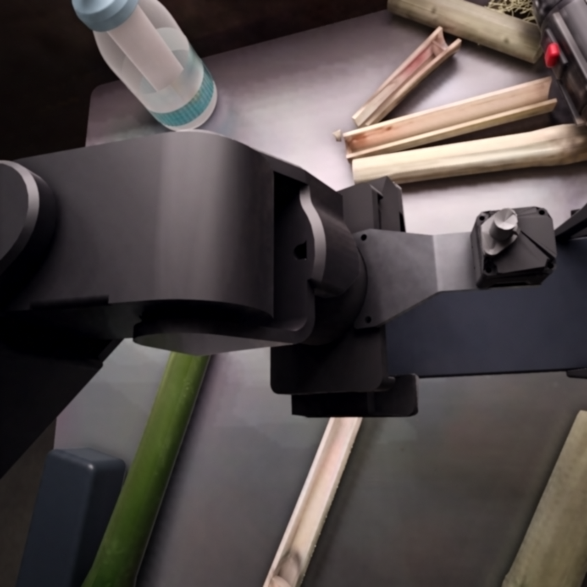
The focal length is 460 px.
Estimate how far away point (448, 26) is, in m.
0.478
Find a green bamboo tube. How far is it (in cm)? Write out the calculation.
Pixel: (141, 484)
Edge pixels: (131, 465), (169, 479)
Size in pixels = √((169 - 131)² + (479 - 465)²) = 40 px
Real size ≈ 3.8 cm
Depth = focal length × real size / size in pixels = 460 × 3.8 / 40 = 43.7 cm
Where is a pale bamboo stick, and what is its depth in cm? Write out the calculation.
Pixel: (447, 163)
Edge pixels: (468, 141), (473, 173)
Size in pixels = √((473 - 468)² + (173 - 141)²) = 32 px
Real size ≈ 3.0 cm
Depth = focal length × real size / size in pixels = 460 × 3.0 / 32 = 43.1 cm
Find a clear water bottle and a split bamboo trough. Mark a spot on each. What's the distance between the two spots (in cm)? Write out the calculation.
Clear water bottle: at (167, 96), depth ≈ 50.2 cm
Split bamboo trough: at (405, 133), depth ≈ 47.2 cm
Difference in the image plane ≈ 25.9 cm
Depth difference = 50.2 - 47.2 = 3.0 cm
Total distance = √(difference in the image plane² + depth difference²) = √(25.9² + 3.0²) = 26.1 cm
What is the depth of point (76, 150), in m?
0.159
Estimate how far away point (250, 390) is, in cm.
46.2
